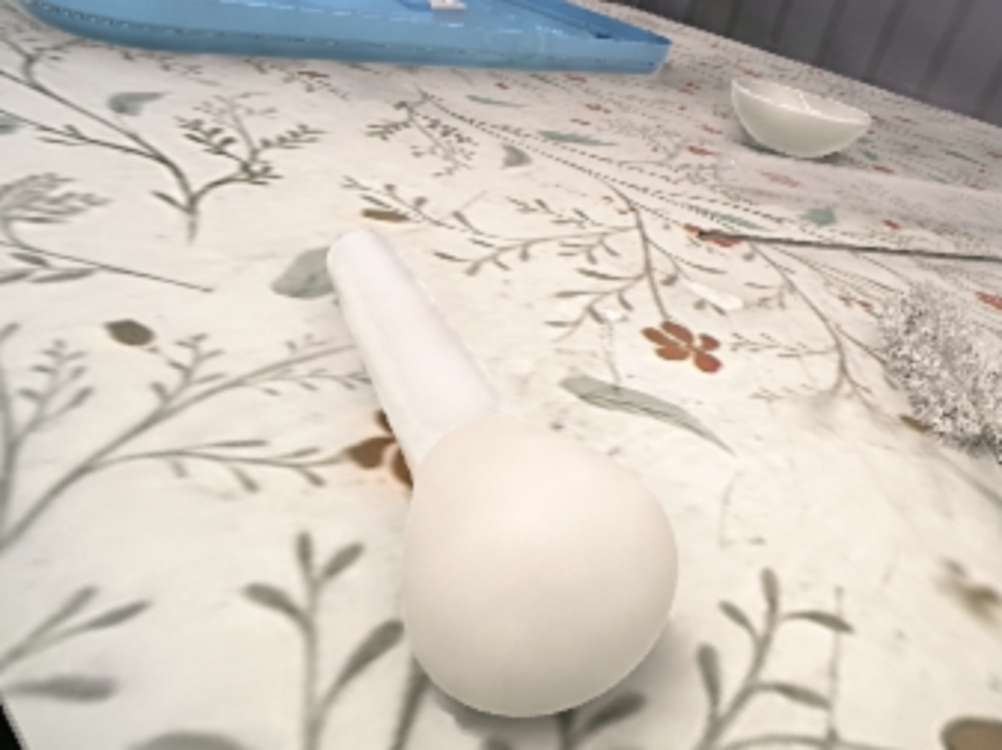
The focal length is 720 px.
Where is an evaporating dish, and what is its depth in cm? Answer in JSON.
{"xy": [768, 120], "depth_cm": 30.5}
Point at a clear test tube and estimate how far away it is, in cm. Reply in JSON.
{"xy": [905, 191], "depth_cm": 26.2}
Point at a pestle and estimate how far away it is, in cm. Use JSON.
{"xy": [506, 620], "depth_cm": 5.7}
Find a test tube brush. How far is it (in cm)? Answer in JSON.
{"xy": [935, 343], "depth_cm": 14.8}
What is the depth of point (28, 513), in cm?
8.0
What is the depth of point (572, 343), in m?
0.138
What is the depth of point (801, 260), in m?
0.210
